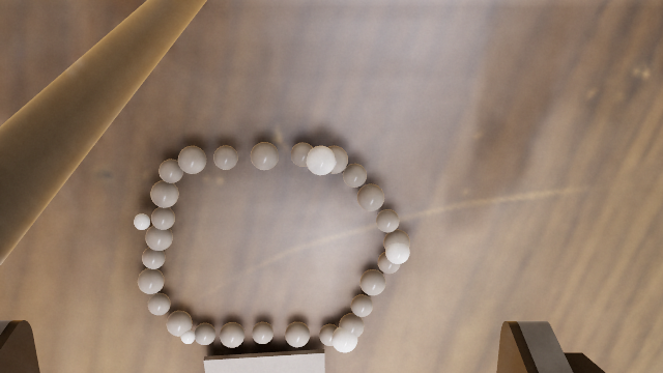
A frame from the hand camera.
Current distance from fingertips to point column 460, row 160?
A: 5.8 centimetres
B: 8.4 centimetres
A
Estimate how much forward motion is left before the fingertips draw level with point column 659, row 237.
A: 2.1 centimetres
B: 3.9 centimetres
B
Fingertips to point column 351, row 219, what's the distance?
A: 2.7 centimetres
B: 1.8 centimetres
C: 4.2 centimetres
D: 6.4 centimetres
C
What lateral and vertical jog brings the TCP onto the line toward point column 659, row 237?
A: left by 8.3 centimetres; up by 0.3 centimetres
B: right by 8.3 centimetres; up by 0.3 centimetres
B
